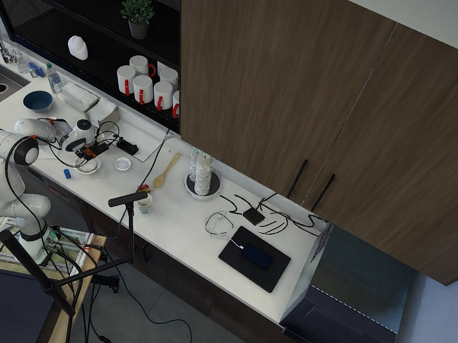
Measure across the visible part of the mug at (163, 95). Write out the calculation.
True size ≈ 12.1 cm
Endpoints: (163, 81), (163, 109)
Size in pixels = 109 - 81 = 28 px
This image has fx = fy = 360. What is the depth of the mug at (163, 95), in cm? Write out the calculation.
Depth = focal length × true size / size in pixels = 360 × 12.1 / 28 = 155.6 cm
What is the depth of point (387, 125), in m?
1.02
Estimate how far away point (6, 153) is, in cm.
140.2
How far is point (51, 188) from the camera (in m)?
2.23
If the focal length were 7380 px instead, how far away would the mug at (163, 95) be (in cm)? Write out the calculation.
Depth = focal length × true size / size in pixels = 7380 × 12.1 / 28 = 3189.2 cm
